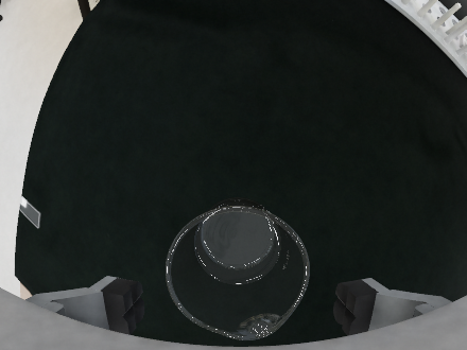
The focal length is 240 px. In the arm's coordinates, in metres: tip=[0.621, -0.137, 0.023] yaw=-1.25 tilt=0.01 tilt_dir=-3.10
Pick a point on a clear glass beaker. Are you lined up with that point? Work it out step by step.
Clear glass beaker: pixel (230, 274)
Where the gripper would land: (238, 249)
Error right in the picture ≈ -0.005 m
Error up in the picture ≈ -0.019 m
Picture right, in the arm's axes = (cos(yaw), sin(yaw)) = (cos(-1.25), sin(-1.25)) = (0.315, -0.949)
Picture up, in the arm's axes = (-sin(yaw), cos(yaw)) = (0.949, 0.315)
Move = error right · picture right + error up · picture up = -0.005 · (0.315, -0.949) + (-0.019) · (0.949, 0.315) = (-0.020, -0.001) m
Target = tip + move = (0.621, -0.137) + (-0.020, -0.001) = (0.601, -0.138) m
Distance to move = √((-0.020)² + (-0.001)²) = 0.02002 m
Lined up (within 0.02 m)? 0.02002 ≥ 0.02, so no
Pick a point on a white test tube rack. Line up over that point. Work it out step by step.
White test tube rack: pixel (429, 20)
Where the gripper would land: (238, 249)
Error right in the picture ≈ 0.255 m
Error up in the picture ≈ 0.265 m
Picture right, in the arm's axes = (cos(yaw), sin(yaw)) = (cos(-1.25), sin(-1.25)) = (0.315, -0.949)
Picture up, in the arm's axes = (-sin(yaw), cos(yaw)) = (0.949, 0.315)
Move = error right · picture right + error up · picture up = 0.255 · (0.315, -0.949) + 0.265 · (0.949, 0.315) = (0.332, -0.159) m
Target = tip + move = (0.621, -0.137) + (0.332, -0.159) = (0.953, -0.296) m
Distance to move = √(0.332² + (-0.159)²) = 0.368 m
Lined up already (within 0.02 m)? 0.368 ≥ 0.02, so no
